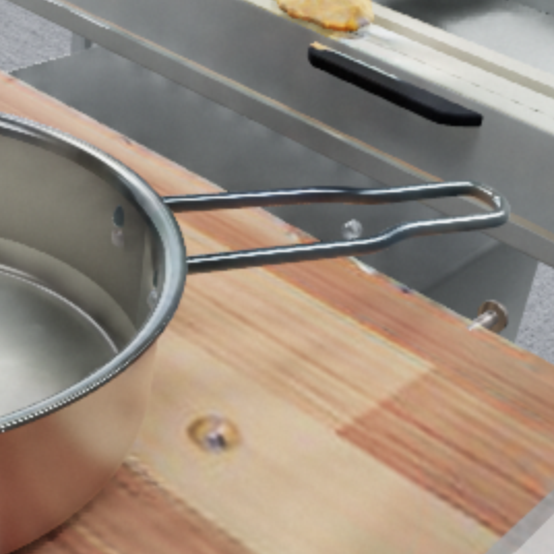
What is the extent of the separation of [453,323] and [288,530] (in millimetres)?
71

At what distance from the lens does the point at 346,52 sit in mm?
373

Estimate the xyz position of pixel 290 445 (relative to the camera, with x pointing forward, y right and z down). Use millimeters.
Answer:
(199, 2, 28)

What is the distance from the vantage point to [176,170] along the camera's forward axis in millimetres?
277

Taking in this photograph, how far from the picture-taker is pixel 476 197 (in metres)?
0.231

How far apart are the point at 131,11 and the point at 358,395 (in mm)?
253

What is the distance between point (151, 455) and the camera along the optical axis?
0.632 feet

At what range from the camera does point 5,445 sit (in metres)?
0.154

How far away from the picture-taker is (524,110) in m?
0.345

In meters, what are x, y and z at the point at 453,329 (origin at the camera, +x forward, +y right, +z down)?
(0.236, 0.035, 0.010)

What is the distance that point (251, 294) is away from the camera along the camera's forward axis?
23.7 cm

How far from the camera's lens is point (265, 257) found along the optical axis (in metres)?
0.198

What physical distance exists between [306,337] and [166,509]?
0.055 metres

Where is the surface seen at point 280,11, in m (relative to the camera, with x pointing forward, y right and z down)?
(0.387, 0.001, -0.085)

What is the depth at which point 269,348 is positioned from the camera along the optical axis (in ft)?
0.729
